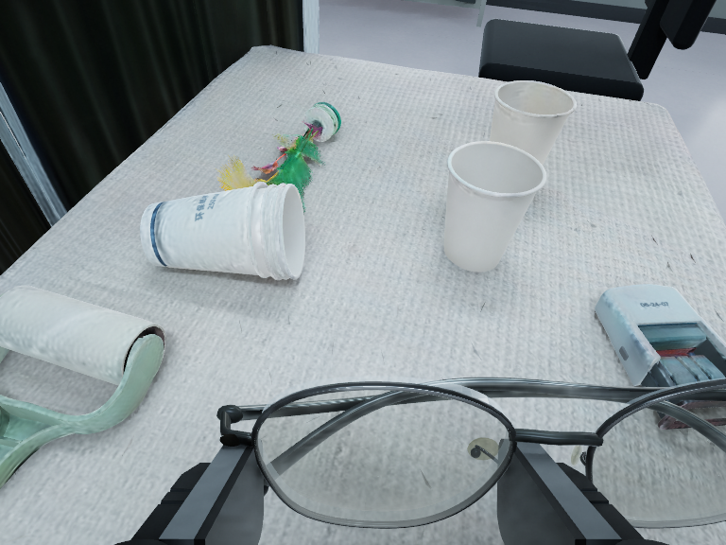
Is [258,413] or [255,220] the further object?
[255,220]

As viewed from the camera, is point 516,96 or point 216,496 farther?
point 516,96

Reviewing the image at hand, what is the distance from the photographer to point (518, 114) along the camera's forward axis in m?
0.421

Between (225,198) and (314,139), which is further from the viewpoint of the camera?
(314,139)

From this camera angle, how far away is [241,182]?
17.24 inches

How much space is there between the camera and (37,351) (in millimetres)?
296

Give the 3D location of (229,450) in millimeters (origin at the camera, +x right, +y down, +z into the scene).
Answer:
(-27, 36, 94)

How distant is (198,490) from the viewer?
79 millimetres

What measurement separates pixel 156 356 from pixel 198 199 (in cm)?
12.1

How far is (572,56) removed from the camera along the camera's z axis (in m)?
1.362

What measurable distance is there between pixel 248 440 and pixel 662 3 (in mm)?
1604

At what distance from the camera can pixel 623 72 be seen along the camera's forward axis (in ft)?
4.259

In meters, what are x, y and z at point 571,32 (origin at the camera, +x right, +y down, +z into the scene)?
(0.664, -0.763, 1.505)

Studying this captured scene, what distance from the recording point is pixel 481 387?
4.15 inches

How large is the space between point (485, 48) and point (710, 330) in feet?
4.195

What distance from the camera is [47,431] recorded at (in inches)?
10.85

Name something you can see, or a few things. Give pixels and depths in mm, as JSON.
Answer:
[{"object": "eyeglasses", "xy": [448, 432], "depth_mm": 90}, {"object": "lint roller", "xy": [47, 326], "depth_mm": 293}]
